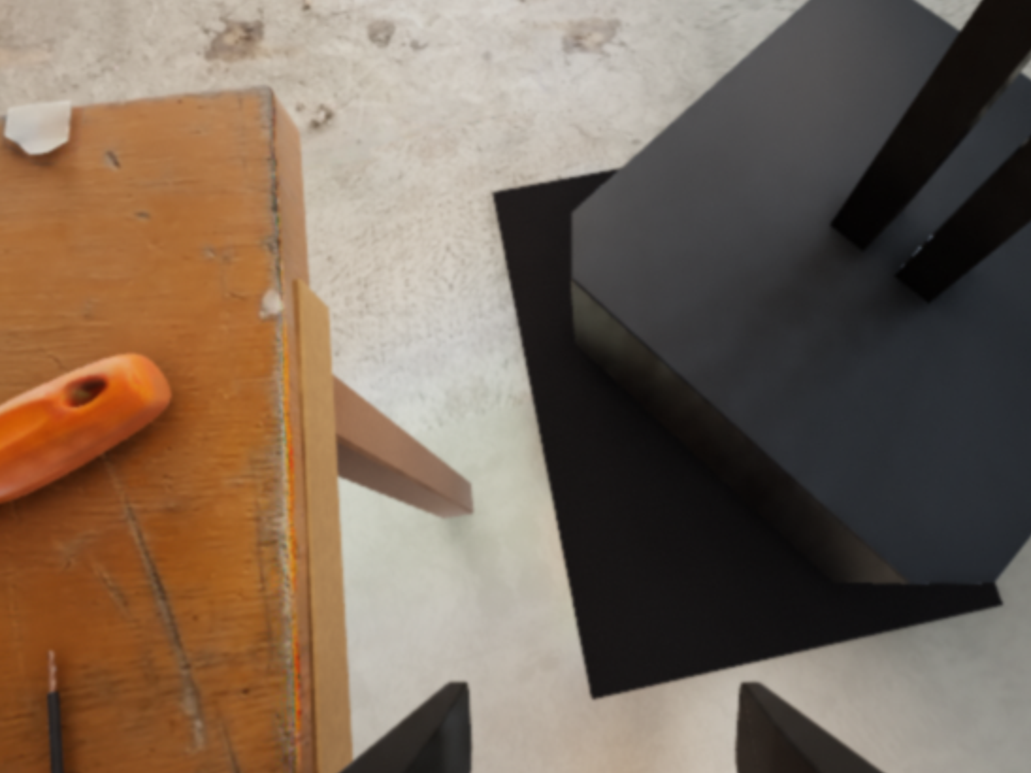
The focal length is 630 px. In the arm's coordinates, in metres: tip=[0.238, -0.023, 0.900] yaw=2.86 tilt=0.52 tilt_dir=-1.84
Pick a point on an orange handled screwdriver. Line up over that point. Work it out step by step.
Orange handled screwdriver: pixel (14, 449)
Spot straight below the gripper: (592, 592)
Error right in the picture: about -0.172 m
Error up in the picture: about 0.056 m
Picture right, in the arm's axes = (cos(yaw), sin(yaw)) = (cos(2.86), sin(2.86)) = (-0.961, 0.278)
Picture up, in the arm's axes = (-sin(yaw), cos(yaw)) = (-0.278, -0.961)
Move = error right * picture right + error up * picture up = -0.172 * (-0.961, 0.278) + 0.056 * (-0.278, -0.961) = (0.150, -0.102) m
Target = tip + move = (0.238, -0.023) + (0.150, -0.102) = (0.388, -0.125) m
Length of the move = sqrt(0.150^2 + (-0.102)^2) = 0.181 m
Lined up to begin with (within 0.02 m)? 0.181 >= 0.02, so no
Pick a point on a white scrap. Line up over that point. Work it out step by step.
White scrap: pixel (44, 117)
Spot straight below the gripper: (592, 592)
Error right in the picture: about -0.212 m
Error up in the picture: about 0.190 m
Picture right, in the arm's axes = (cos(yaw), sin(yaw)) = (cos(2.86), sin(2.86)) = (-0.961, 0.278)
Picture up, in the arm's axes = (-sin(yaw), cos(yaw)) = (-0.278, -0.961)
Move = error right * picture right + error up * picture up = -0.212 * (-0.961, 0.278) + 0.190 * (-0.278, -0.961) = (0.151, -0.242) m
Target = tip + move = (0.238, -0.023) + (0.151, -0.242) = (0.389, -0.265) m
Length of the move = sqrt(0.151^2 + (-0.242)^2) = 0.285 m
Lined up to begin with (within 0.02 m)? 0.285 >= 0.02, so no
